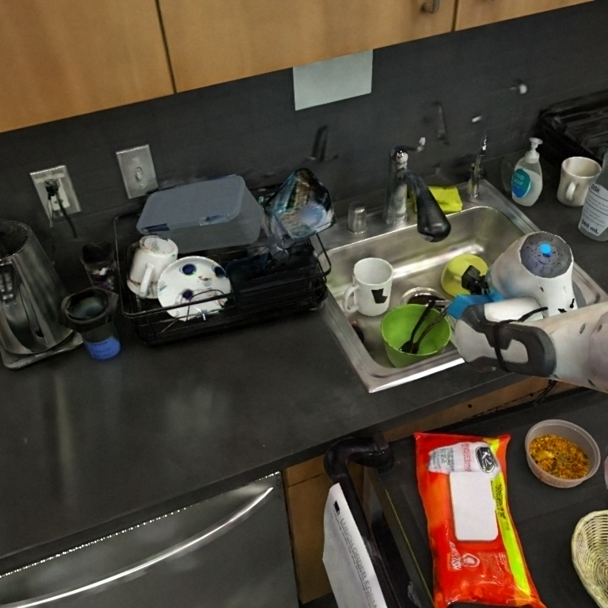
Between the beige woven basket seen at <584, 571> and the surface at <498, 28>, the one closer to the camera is the beige woven basket seen at <584, 571>.
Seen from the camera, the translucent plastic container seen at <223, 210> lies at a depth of 121 cm.
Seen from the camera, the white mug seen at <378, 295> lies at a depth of 142 cm.
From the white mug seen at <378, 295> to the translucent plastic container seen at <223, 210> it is 41 cm.
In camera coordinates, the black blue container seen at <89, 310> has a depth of 123 cm.
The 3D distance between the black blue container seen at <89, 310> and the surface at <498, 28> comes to 106 cm.
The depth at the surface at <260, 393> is 117 cm.
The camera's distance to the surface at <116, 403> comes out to 117 cm.
